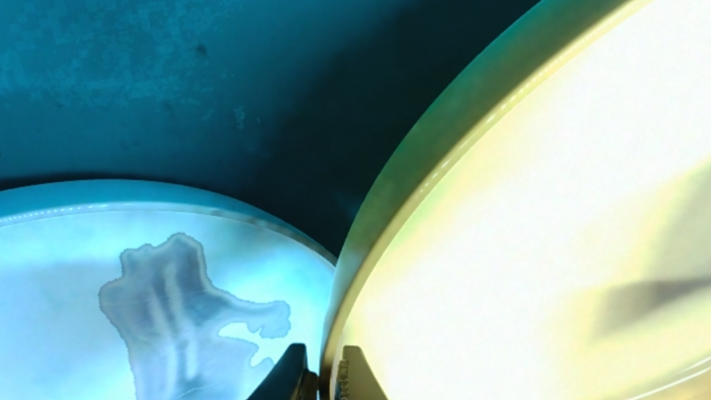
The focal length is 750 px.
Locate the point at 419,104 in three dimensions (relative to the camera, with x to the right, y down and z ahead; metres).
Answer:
(0.017, -0.026, 0.200)

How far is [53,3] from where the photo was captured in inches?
6.08

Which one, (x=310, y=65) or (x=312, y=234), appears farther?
(x=312, y=234)

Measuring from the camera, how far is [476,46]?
7.57 inches

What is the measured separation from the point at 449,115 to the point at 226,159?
9.8 centimetres

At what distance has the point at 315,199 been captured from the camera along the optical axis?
21.4 cm

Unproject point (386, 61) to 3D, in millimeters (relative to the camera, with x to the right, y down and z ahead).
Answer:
(8, -35, 188)

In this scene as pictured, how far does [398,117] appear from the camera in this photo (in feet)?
0.661

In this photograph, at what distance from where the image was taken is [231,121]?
0.614 ft

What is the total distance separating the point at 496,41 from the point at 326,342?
0.187 feet

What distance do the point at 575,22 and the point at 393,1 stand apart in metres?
0.084

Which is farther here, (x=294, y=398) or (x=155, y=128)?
(x=155, y=128)

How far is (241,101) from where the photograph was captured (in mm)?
184

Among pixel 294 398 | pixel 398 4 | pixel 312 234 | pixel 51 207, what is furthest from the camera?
pixel 312 234

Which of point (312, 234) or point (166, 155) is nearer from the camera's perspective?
point (166, 155)

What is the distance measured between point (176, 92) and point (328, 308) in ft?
0.243

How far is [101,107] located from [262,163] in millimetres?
44

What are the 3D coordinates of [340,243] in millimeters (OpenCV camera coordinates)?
(-5, 13, 229)

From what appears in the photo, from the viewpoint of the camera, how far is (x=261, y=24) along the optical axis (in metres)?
0.171

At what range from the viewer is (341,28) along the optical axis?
178mm

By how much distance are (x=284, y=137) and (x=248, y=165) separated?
0.042ft

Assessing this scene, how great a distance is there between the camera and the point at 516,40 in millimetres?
107

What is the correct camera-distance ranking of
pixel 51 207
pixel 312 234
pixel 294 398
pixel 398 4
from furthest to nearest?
1. pixel 312 234
2. pixel 398 4
3. pixel 51 207
4. pixel 294 398
